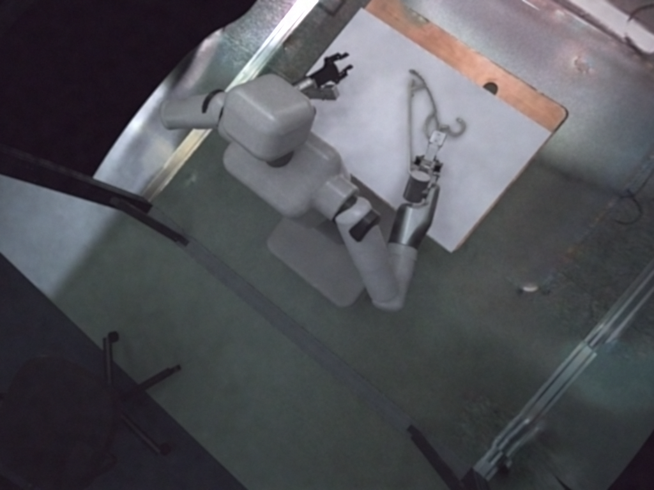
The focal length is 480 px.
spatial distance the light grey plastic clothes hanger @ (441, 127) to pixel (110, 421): 1.7 metres.
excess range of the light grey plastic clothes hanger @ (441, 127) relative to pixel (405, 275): 0.3 metres.
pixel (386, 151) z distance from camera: 1.6 metres.
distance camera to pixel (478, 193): 1.6 metres.
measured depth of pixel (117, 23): 2.1 metres.
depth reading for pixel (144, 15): 2.2 metres.
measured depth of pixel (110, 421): 1.9 metres.
